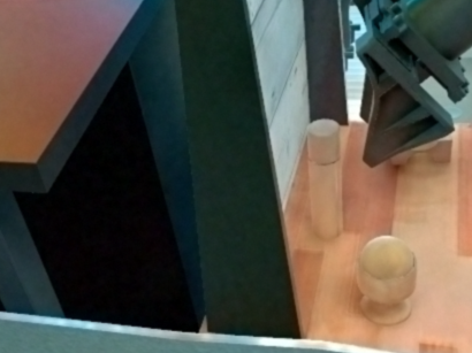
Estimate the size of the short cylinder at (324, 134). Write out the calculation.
Physical size ~ 3.9 cm
Edge pixels: (324, 119), (324, 162)
Size in the image = 162 - 119 = 43 px
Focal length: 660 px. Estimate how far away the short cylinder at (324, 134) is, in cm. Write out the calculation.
Distance = focal length * physical size / size in the image = 660 * 3.9 / 43 = 59.9 cm
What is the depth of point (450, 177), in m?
0.69
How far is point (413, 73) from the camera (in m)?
0.48
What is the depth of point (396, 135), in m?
0.53
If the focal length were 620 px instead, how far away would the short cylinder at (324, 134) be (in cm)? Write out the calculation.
Distance = focal length * physical size / size in the image = 620 * 3.9 / 43 = 56.2 cm
